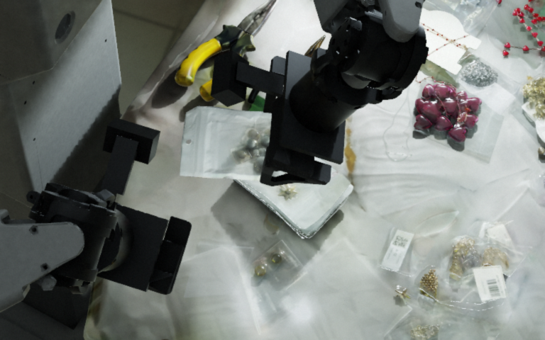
Of the two, point <317, 6> and point <49, 163>, the one nearest the camera is point <317, 6>.
Seen from the camera, point <120, 260> lies at a depth of 4.5 ft.
The range from the camera to the empty zip bag @ <206, 265> is 5.3 ft.
Looking through the camera, point <55, 303> is about 6.8 ft away.
The straight-line distance between the empty zip bag @ <206, 265> and point <519, 47> is 1.4 ft.
The distance from point <49, 163> to point <317, 6> is 1.3 ft.
The photo places point <246, 36> at a depth of 5.6 ft.
